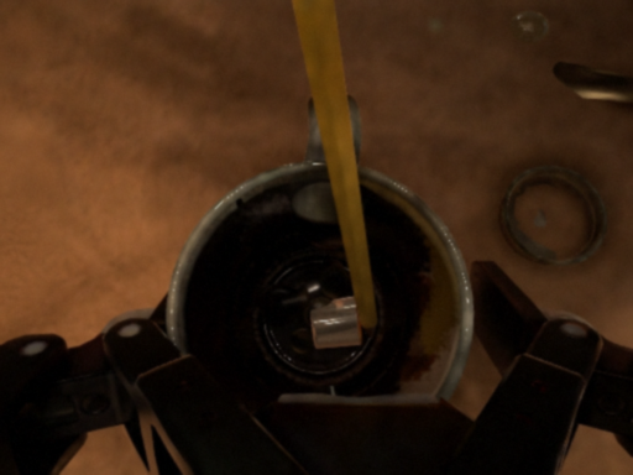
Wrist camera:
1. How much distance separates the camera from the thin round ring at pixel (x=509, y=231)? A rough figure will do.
7 inches
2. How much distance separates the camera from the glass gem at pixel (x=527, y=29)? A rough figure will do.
8 inches
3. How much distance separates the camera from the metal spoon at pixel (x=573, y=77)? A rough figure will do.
8 inches
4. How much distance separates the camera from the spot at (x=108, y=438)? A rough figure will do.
7 inches
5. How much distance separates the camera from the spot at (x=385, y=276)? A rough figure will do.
6 inches
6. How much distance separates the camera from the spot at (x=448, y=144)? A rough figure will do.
8 inches
